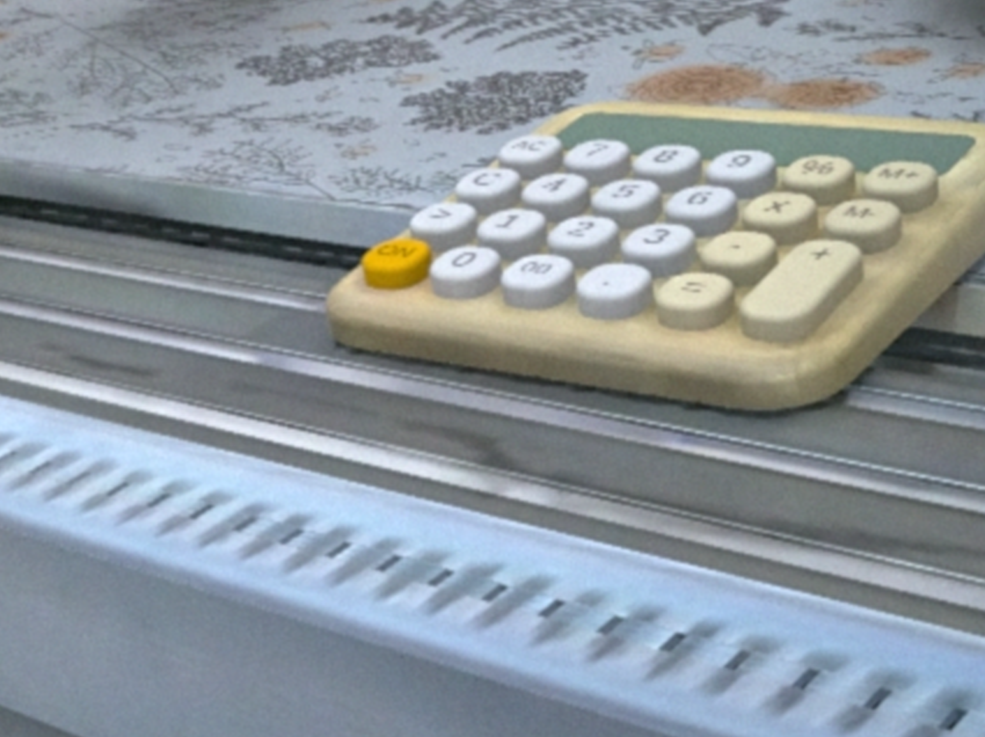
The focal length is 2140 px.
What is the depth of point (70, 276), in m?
0.568
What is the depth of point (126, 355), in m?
0.508
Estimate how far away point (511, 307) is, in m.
0.468
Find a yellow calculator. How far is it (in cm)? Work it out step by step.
Location: (759, 318)
Edges: (396, 238), (963, 271)
Size in pixels = sqrt((963 - 396)**2 + (271 - 238)**2) = 568 px
Physical size ~ 12.4 cm
Depth = focal length * physical size / size in pixels = 2140 * 12.4 / 568 = 46.7 cm
